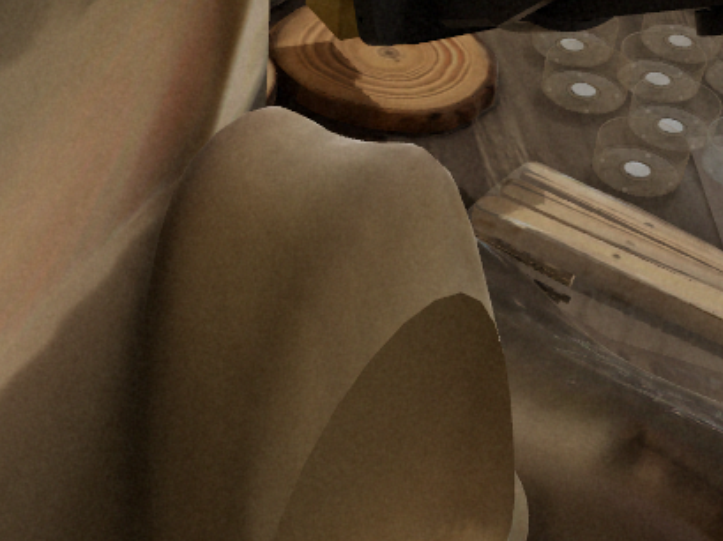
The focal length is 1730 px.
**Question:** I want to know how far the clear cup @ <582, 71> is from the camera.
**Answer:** ~0.747 m

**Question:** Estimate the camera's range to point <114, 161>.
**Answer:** ~0.391 m

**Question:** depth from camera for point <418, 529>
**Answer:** ~0.375 m

